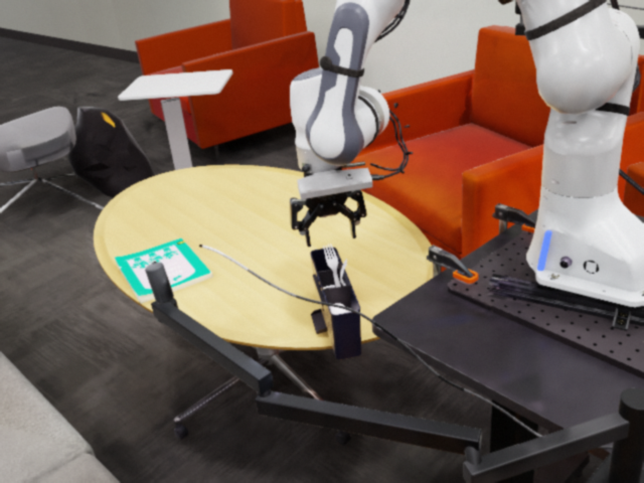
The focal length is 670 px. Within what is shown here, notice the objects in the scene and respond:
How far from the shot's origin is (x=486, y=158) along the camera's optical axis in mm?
2385

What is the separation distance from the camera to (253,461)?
6.057ft

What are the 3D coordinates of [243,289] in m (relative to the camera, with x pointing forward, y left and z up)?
(1.604, 0.189, -0.115)

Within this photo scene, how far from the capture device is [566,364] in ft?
3.174

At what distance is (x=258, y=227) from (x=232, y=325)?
45.2cm

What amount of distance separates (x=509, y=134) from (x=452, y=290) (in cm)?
155.1

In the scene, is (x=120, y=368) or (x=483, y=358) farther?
(x=120, y=368)

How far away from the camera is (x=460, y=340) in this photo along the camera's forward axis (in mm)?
1037

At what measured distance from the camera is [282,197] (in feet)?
6.651

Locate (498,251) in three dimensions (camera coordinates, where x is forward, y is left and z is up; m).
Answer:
(1.235, -0.326, -0.018)

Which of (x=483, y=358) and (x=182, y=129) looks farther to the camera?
(x=182, y=129)

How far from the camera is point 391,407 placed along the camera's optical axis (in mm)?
1977

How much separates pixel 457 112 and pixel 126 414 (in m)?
1.681

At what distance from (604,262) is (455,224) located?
3.342ft

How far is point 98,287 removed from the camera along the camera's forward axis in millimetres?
2712

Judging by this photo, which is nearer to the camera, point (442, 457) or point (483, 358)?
point (483, 358)

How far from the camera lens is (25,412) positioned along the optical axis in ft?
4.826
